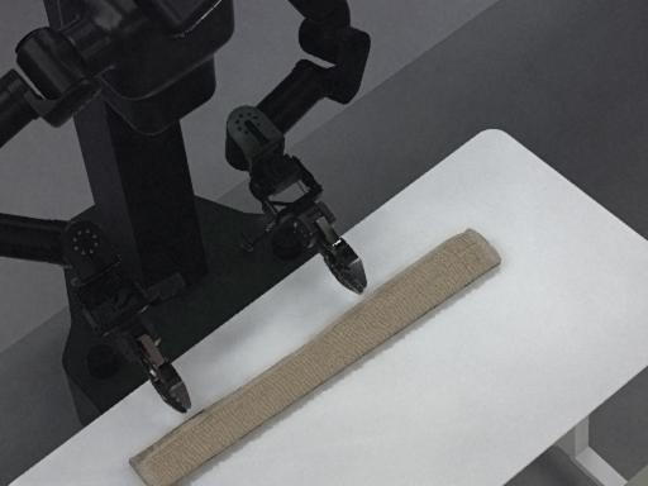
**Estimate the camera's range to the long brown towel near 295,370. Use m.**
Depth: 4.00m.

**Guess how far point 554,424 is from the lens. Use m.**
I'd say 3.93m.

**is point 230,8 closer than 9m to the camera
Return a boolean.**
true

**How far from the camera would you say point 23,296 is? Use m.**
5.19m or so.

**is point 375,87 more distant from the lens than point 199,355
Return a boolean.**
true

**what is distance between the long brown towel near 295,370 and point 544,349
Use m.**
It's about 0.44m.

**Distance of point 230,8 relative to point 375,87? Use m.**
It comes to 1.58m.

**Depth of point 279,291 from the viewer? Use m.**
Estimated at 4.16m.

